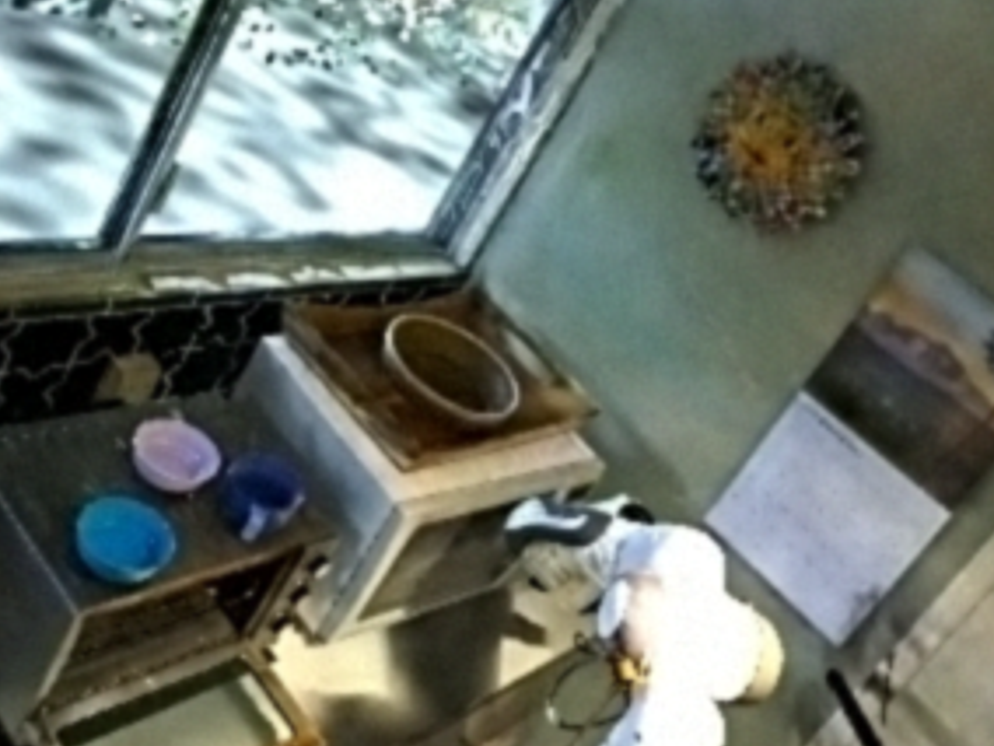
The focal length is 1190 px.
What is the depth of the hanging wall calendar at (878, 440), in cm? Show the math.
Actual span: about 60.1 cm
Edges: (764, 577), (993, 303)
Span in the image = sqrt((993 - 764)^2 + (577 - 303)^2) = 357 px
Depth = focal length * actual span / span in the image = 1190 * 60.1 / 357 = 200.3 cm
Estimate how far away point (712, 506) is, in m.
2.113
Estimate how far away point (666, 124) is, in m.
2.148
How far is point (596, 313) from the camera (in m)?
2.243
